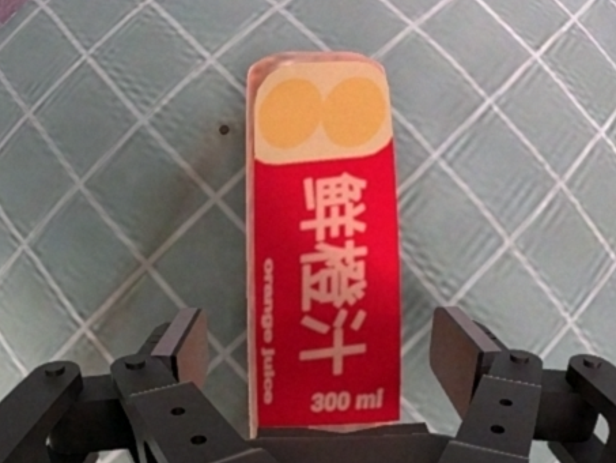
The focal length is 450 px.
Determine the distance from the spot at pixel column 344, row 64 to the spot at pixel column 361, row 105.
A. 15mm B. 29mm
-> A
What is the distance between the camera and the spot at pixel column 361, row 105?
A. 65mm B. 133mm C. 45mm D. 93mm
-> B
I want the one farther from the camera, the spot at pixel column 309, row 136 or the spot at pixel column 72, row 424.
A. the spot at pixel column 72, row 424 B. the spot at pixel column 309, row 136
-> B
